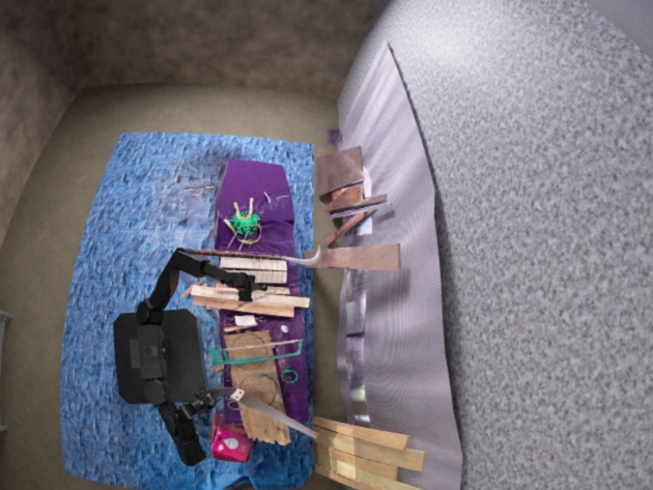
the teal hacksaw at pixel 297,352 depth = 146.1 cm
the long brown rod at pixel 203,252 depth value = 157.0 cm
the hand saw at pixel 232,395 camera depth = 116.1 cm
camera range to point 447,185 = 124.3 cm
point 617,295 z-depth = 46.0 cm
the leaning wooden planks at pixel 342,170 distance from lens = 240.6 cm
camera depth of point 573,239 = 61.6 cm
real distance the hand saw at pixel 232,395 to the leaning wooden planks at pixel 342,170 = 189.5 cm
